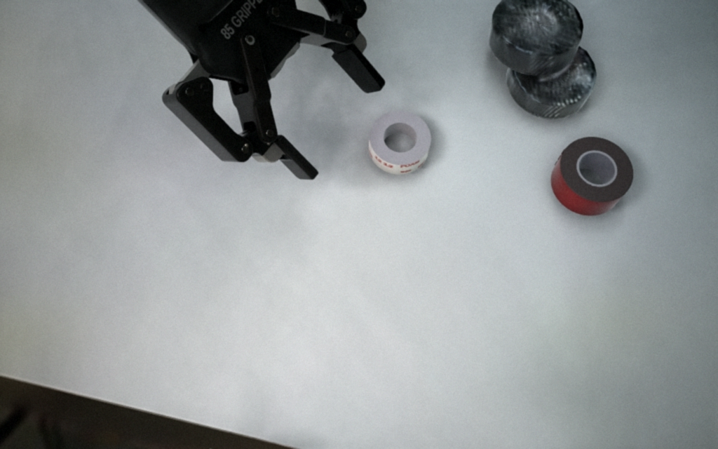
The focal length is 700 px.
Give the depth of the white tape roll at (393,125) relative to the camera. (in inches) 20.6
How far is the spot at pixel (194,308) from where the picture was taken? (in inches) 19.0
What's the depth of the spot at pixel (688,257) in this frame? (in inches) 19.9
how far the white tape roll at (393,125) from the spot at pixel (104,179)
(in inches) 8.7
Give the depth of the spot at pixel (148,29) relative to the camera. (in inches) 22.4
